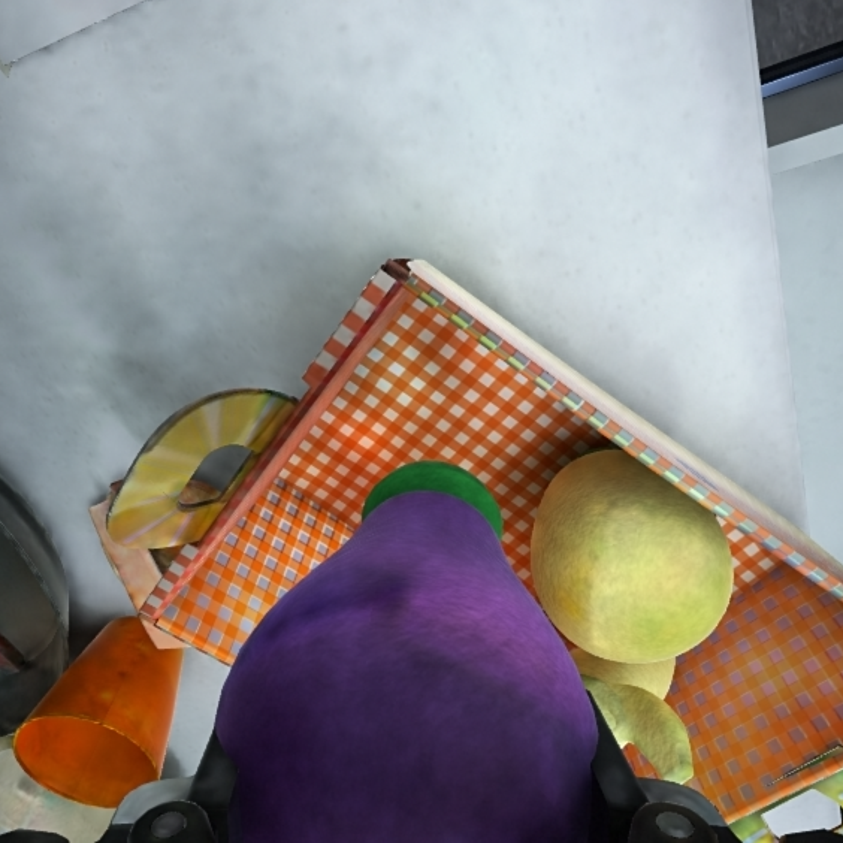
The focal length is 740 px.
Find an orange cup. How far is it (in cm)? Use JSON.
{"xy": [121, 740], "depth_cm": 43.7}
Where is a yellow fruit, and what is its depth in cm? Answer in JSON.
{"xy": [607, 598], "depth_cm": 25.8}
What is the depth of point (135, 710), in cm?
38.6
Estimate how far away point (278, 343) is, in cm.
33.6
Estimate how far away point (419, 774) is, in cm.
11.3
